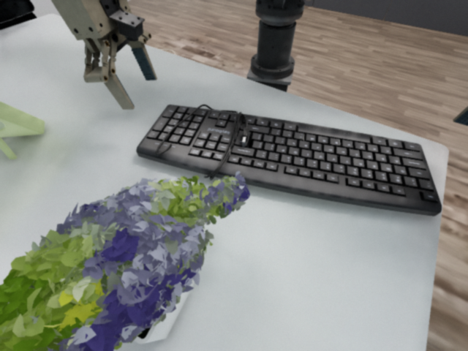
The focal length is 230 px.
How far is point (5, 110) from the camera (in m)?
0.345
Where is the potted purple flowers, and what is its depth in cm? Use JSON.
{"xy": [110, 284], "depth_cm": 12.3}
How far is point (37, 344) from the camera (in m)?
0.109
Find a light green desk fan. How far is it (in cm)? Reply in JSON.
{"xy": [20, 121], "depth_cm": 36.9}
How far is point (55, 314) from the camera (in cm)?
11.7
